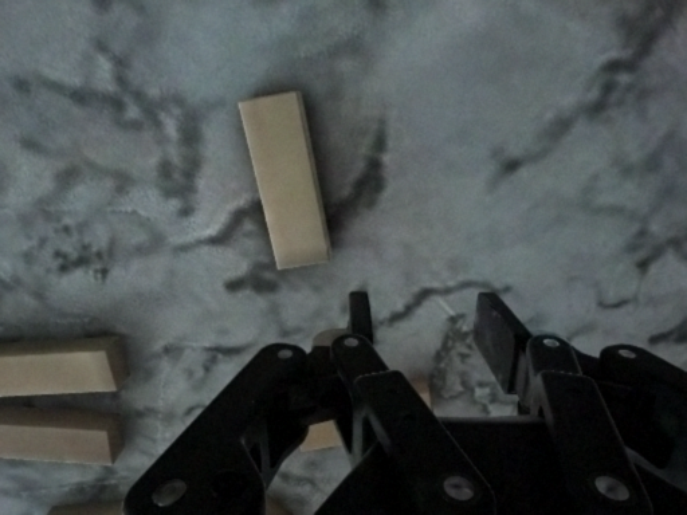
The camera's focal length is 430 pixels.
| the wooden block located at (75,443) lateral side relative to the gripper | Left. |
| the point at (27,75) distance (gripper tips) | 20.0 cm. |
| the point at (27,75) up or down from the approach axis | Up. |
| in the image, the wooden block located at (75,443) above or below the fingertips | Below. |
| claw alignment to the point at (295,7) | 5.0 cm left; 11.7 cm up. |
